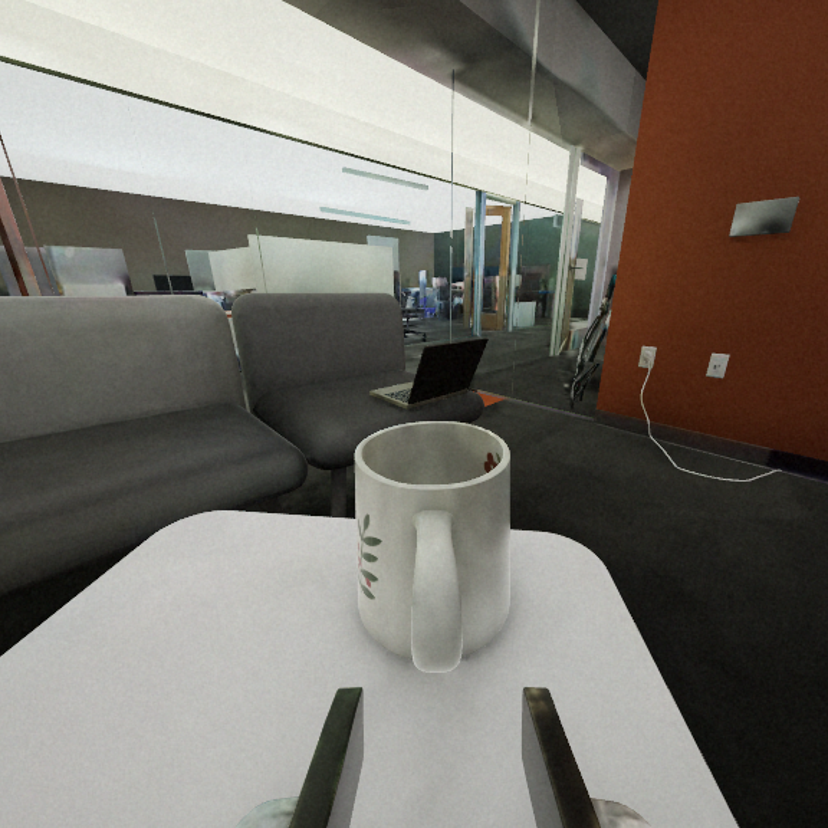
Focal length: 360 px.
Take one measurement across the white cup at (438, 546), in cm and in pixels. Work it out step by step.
True size ≈ 8.5 cm
Endpoints: (356, 546), (509, 546)
Size in pixels = 509 - 356 = 153 px
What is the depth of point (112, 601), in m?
0.23
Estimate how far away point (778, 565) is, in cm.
111.9
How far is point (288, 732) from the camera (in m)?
0.16
